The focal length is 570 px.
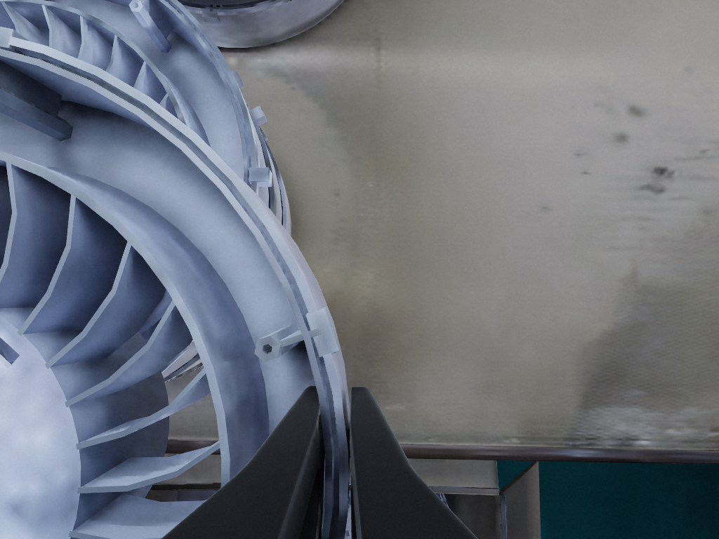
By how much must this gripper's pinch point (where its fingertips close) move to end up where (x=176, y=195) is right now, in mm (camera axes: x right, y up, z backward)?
(-37, 44, -17)

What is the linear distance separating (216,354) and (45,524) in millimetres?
40

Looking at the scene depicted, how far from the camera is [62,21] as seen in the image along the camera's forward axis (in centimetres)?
19.4

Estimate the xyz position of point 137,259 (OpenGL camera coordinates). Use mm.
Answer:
(-40, 2, -102)

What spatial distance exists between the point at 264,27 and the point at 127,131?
0.627 ft

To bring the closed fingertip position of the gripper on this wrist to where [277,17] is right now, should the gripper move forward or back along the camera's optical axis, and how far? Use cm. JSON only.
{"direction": "forward", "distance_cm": 17.9}

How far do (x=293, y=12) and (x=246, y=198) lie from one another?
0.740ft

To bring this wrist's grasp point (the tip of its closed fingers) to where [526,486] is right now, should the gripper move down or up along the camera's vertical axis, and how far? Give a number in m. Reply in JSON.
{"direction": "down", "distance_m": 0.168}

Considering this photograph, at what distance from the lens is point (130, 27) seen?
0.698 ft

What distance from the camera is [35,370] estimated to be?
0.098 metres

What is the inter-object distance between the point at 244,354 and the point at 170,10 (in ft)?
0.421

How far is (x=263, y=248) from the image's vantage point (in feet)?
0.320

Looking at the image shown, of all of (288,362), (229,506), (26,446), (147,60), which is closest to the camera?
(229,506)

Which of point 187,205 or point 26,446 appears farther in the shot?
point 187,205

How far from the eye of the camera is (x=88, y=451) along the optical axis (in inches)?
3.95

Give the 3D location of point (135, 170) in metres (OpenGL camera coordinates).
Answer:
(-0.050, 0.022, -0.127)

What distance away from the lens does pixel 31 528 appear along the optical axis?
0.319 ft

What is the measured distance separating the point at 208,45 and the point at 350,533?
1.746 feet

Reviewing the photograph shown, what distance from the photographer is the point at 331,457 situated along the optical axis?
0.096 m

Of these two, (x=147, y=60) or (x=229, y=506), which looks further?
(x=147, y=60)

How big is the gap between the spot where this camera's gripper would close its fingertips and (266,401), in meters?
0.022

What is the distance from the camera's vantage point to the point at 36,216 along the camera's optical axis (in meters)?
0.104

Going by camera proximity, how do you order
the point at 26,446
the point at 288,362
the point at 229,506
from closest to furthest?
the point at 229,506, the point at 26,446, the point at 288,362

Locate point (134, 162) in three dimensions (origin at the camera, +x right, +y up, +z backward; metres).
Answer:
(-0.051, 0.024, -0.128)

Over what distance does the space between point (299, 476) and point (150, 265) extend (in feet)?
0.154

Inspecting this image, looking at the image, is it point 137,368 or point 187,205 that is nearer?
point 137,368

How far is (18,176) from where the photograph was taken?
0.331 feet
